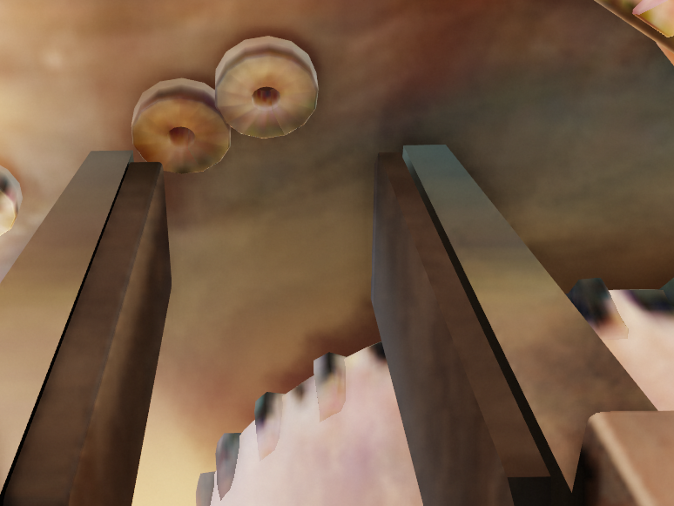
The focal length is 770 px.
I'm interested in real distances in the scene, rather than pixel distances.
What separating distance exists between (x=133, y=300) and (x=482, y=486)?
0.03m

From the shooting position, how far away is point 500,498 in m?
0.04

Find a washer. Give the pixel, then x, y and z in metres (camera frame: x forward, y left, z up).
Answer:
(186, 101), at (0.068, 0.014, 0.014)

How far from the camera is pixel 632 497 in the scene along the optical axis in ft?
0.10

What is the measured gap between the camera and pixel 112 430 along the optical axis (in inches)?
1.83

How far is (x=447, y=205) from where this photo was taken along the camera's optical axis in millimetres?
63

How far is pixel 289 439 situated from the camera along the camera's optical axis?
0.289ft

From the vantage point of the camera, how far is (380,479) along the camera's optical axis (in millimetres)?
75

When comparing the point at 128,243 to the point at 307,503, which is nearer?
the point at 128,243

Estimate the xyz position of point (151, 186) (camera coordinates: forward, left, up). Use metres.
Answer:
(0.066, 0.016, 0.006)

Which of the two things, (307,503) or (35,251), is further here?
(307,503)

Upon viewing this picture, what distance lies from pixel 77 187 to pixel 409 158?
3.0 cm

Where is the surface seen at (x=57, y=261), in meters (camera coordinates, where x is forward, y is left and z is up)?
(0.053, 0.020, -0.001)

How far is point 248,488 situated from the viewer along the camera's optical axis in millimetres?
90

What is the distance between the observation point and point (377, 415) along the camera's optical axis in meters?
0.08

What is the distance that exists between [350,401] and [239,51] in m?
0.04

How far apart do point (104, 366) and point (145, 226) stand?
0.060 feet

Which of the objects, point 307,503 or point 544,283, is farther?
point 307,503
